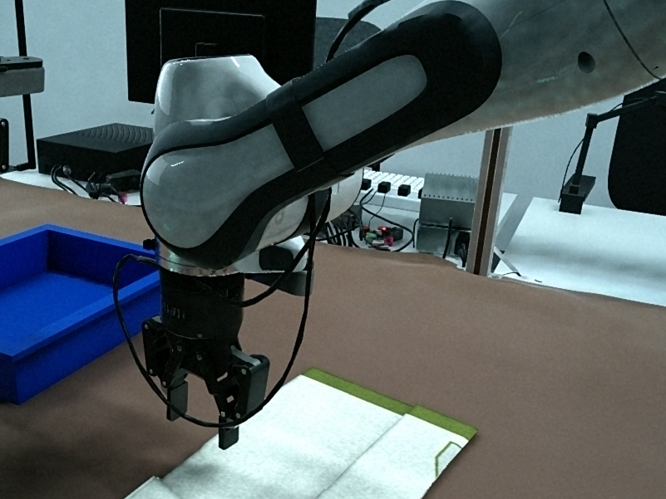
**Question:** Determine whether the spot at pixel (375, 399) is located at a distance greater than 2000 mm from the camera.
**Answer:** Nope

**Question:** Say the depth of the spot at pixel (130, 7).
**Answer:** About 1928 mm.

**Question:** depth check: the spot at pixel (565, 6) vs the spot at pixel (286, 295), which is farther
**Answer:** The spot at pixel (286, 295) is further.

